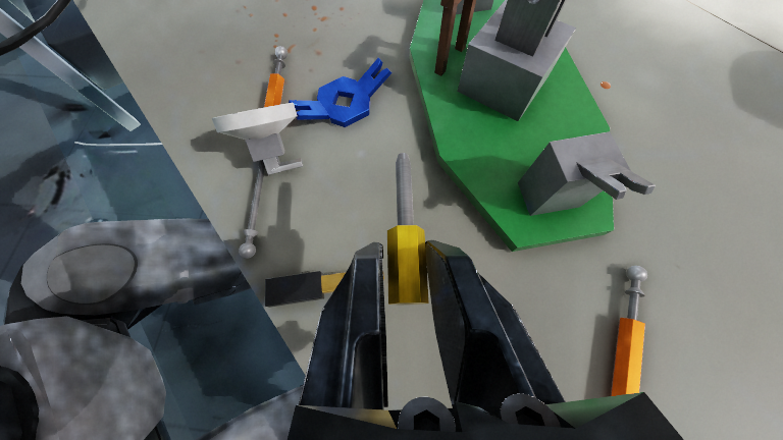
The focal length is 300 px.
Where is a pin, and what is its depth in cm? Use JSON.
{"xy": [405, 237], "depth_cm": 10.0}
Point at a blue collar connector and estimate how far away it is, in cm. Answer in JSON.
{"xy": [322, 106], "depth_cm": 20.6}
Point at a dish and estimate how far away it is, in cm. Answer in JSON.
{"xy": [242, 124], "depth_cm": 15.6}
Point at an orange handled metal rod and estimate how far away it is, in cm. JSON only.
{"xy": [251, 249], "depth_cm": 16.9}
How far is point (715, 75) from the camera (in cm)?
21.7
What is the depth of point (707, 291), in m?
0.162
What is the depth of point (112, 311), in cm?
27.8
